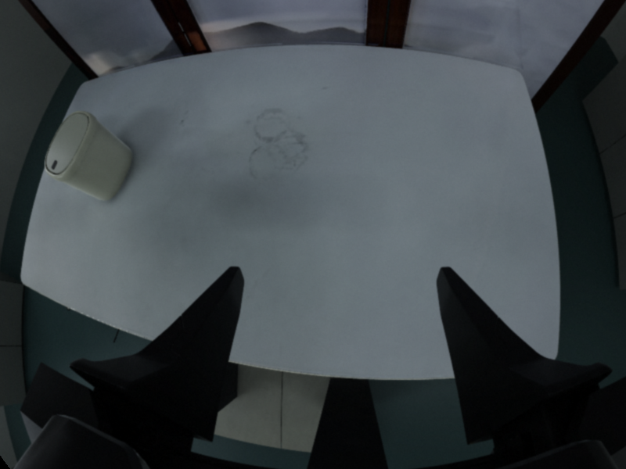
In the pointing direction, the distance still to close between the jaws and the surface at (196, 194) is 29 cm.
Compared with the jaws, the surface at (196, 194) is off to the left.
Relative to the end effector, the surface at (332, 341) falls on the left.
The remaining forward travel before the fingers are even with the surface at (488, 255) is 20 cm.
The off-center distance of the surface at (488, 255) from the gripper centerline is 22 cm to the right.
The approach depth from the fingertips to the surface at (332, 341) is about 12 cm.
